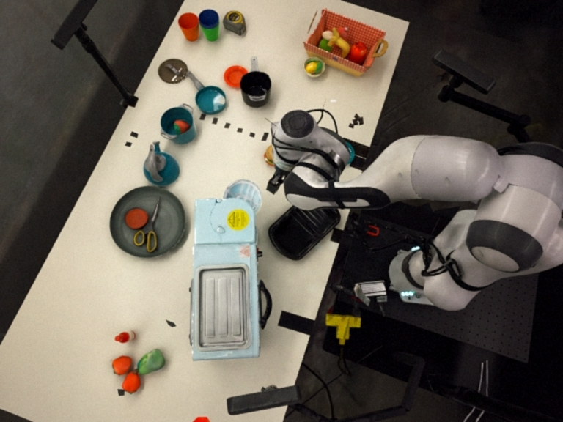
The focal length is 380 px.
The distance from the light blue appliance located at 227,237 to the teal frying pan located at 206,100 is 63 cm.
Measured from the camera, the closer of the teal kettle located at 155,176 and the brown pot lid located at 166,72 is the teal kettle.
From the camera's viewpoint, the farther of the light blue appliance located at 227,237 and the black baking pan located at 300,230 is the black baking pan.
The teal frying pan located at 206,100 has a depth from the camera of 144 cm.
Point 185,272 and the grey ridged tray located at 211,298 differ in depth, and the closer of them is the grey ridged tray located at 211,298.
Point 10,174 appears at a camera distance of 135 cm.
